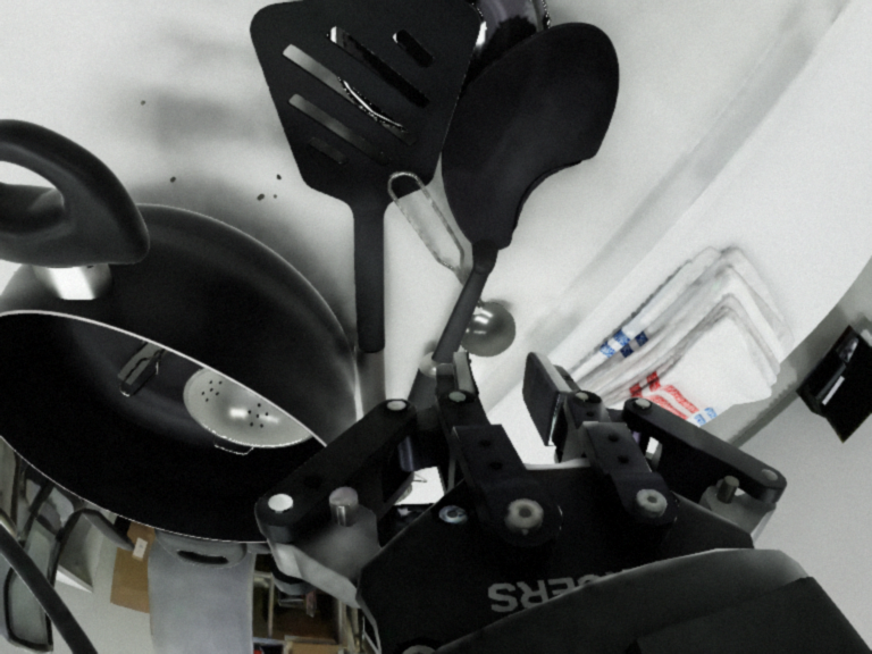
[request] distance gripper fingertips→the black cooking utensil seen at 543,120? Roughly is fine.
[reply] About 12 cm from the black cooking utensil seen at 543,120.
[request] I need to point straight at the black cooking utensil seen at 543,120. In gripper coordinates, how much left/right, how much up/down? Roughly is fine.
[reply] The in-plane displacement from the gripper axis to the black cooking utensil seen at 543,120 amounts to 3 cm to the right and 11 cm up.
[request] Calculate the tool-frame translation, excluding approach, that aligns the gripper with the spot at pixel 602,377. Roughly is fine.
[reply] To center the spot at pixel 602,377 on the tool axis, the gripper moves 11 cm to the right and 6 cm down.
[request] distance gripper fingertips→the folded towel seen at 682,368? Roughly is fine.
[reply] About 17 cm from the folded towel seen at 682,368.
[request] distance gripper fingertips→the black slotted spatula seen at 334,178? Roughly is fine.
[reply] About 12 cm from the black slotted spatula seen at 334,178.
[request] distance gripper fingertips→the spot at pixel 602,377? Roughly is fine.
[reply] About 17 cm from the spot at pixel 602,377.
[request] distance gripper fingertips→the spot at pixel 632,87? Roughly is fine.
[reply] About 16 cm from the spot at pixel 632,87.
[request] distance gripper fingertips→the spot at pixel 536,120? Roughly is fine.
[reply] About 12 cm from the spot at pixel 536,120.
